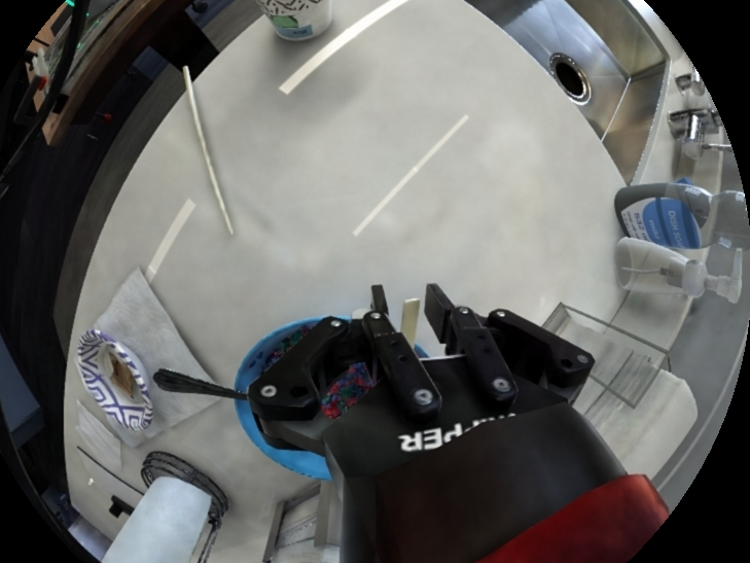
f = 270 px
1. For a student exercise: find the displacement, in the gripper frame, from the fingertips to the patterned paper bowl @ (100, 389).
40.1 centimetres left, 17.1 centimetres down, 3.0 centimetres forward
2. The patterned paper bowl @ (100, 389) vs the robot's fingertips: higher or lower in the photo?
lower
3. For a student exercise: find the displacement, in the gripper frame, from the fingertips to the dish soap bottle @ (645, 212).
30.3 centimetres right, 7.7 centimetres up, 3.0 centimetres forward
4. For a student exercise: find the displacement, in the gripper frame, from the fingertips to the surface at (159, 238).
23.8 centimetres left, 2.7 centimetres up, 8.9 centimetres forward
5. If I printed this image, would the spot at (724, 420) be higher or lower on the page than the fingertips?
lower
